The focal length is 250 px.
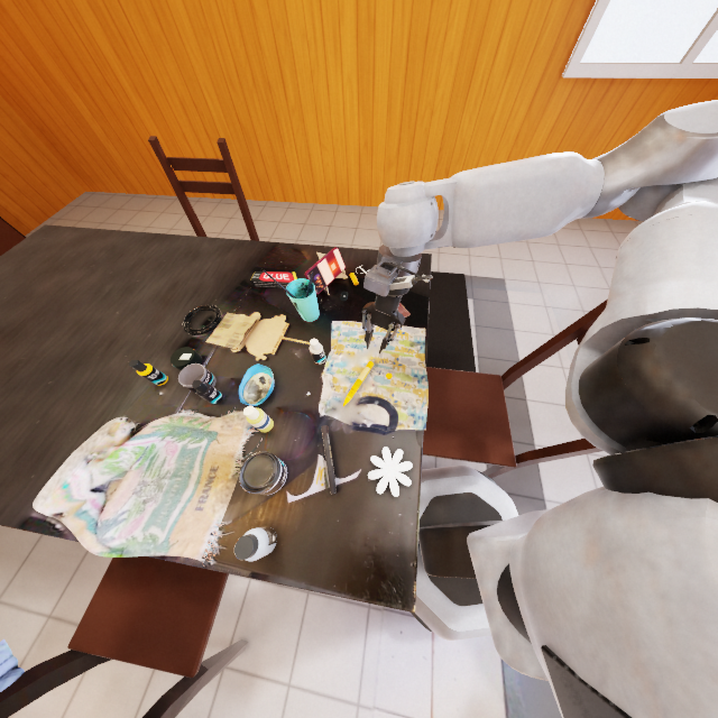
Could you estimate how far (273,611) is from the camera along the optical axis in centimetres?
100.9

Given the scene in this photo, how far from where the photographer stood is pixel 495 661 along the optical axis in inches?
36.51

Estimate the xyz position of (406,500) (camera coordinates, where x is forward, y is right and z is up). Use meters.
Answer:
(0.501, 0.097, -0.289)

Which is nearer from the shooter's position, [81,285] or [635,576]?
[635,576]

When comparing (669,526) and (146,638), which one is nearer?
(669,526)

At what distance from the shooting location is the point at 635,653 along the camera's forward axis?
0.146 meters

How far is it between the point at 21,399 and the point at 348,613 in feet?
4.251

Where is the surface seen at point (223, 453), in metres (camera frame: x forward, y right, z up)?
(0.552, -0.303, -0.213)

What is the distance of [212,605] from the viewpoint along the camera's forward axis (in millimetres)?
691

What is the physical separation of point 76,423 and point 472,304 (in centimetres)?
205.2

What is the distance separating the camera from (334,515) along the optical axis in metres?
0.490

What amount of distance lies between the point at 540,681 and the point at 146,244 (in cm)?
221.0

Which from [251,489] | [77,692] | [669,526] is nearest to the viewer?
[669,526]

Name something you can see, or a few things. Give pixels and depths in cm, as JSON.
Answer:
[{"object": "wooden chair", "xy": [456, 410], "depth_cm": 96.4}, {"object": "printed tea towel", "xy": [148, 489], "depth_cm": 51.6}, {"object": "wooden sign", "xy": [254, 343], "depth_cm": 70.3}]

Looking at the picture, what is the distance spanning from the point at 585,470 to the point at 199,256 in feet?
6.606

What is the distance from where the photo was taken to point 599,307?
659 millimetres

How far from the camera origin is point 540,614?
23.0 cm

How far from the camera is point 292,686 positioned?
2.975 feet
